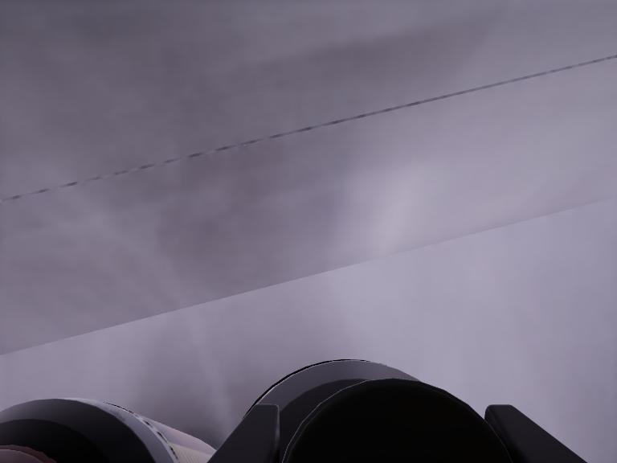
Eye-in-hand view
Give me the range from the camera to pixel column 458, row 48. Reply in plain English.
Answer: Pixel column 458, row 48 appears at a camera distance of 0.188 meters.
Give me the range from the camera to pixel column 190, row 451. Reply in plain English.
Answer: Pixel column 190, row 451 appears at a camera distance of 0.235 meters.
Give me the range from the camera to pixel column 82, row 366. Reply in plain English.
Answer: Pixel column 82, row 366 appears at a camera distance of 0.350 meters.
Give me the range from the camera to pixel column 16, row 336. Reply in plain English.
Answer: Pixel column 16, row 336 appears at a camera distance of 0.328 meters.
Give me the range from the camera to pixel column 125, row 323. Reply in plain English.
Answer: Pixel column 125, row 323 appears at a camera distance of 0.357 meters.
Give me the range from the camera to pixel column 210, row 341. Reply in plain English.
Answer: Pixel column 210, row 341 appears at a camera distance of 0.355 meters.
